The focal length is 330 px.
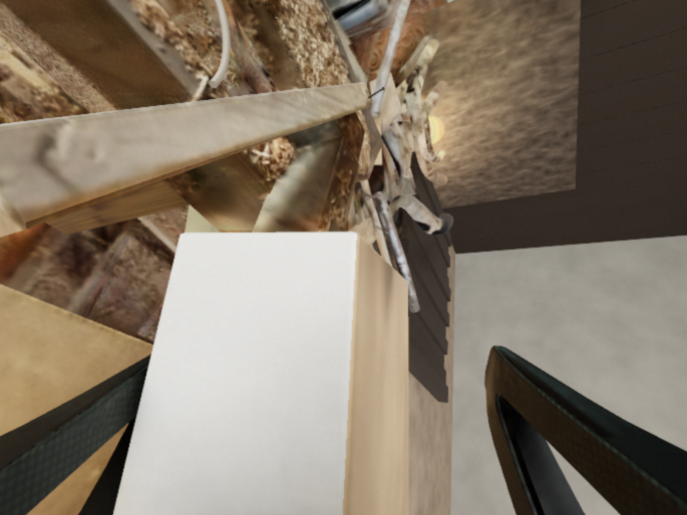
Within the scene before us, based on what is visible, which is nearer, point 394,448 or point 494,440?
point 494,440

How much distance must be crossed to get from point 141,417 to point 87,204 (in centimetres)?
6.8

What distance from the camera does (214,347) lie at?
77mm

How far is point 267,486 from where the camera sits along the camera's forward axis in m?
0.066

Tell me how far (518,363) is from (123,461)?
99mm

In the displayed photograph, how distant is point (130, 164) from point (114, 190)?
0.013 meters

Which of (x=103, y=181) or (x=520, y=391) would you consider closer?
(x=520, y=391)

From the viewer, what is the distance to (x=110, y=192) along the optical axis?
4.24 inches

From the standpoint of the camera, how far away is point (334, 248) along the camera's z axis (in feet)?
0.249

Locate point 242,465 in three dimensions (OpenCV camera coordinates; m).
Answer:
(-0.020, 0.040, 0.068)

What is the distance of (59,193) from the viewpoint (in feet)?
0.312

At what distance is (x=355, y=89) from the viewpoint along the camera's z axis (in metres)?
0.338

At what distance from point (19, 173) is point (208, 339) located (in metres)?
0.071

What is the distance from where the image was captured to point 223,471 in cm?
6.9

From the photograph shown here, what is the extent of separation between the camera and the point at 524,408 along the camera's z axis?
0.257ft

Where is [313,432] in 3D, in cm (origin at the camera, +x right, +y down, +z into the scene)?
(-0.6, 3.3, 6.6)

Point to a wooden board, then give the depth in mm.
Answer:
[24, 161], 88 mm

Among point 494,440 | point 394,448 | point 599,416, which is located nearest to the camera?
point 599,416
